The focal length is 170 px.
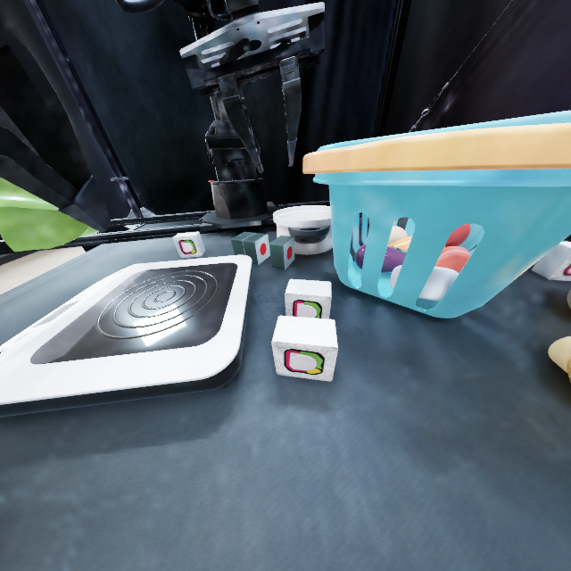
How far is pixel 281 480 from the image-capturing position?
0.08 metres

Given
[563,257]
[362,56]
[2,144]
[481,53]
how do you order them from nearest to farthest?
[2,144], [563,257], [481,53], [362,56]

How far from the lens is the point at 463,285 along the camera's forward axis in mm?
117

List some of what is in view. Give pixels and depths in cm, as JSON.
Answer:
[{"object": "white slab", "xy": [194, 328], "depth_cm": 11.5}, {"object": "white block", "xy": [184, 246], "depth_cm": 28.6}, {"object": "blue basket", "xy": [507, 206], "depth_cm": 8.6}, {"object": "dark green block", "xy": [282, 256], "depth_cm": 23.1}]

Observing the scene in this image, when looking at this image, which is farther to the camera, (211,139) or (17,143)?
(211,139)

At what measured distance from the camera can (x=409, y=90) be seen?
1.379 ft

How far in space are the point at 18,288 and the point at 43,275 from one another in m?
0.04

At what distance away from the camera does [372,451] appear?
8.6 cm

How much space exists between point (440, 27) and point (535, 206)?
575 mm

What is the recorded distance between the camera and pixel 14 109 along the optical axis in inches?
3.01

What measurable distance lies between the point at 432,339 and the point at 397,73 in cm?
69.1

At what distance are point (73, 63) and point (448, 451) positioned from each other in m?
0.84

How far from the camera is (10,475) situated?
0.09 meters

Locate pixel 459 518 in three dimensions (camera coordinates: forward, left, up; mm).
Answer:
(68, -69, -93)

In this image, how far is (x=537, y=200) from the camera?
0.262 feet

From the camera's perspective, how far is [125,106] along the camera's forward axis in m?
0.41

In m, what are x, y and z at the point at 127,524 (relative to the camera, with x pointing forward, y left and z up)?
(0.071, 0.066, -0.100)

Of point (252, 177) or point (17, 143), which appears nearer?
point (17, 143)
